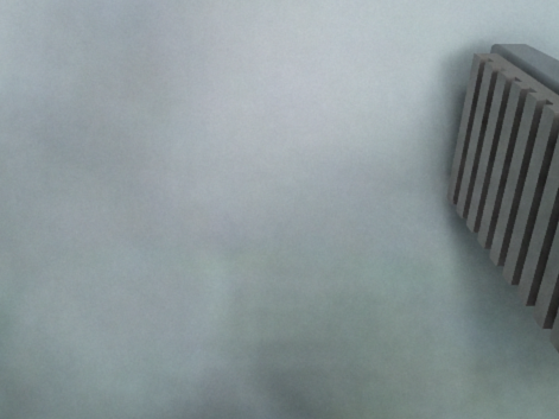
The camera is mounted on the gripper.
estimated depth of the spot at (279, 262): 104 mm
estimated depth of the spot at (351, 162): 104 mm
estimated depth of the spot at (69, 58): 98 mm
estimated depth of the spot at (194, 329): 103 mm
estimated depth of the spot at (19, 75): 97 mm
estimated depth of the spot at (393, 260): 106 mm
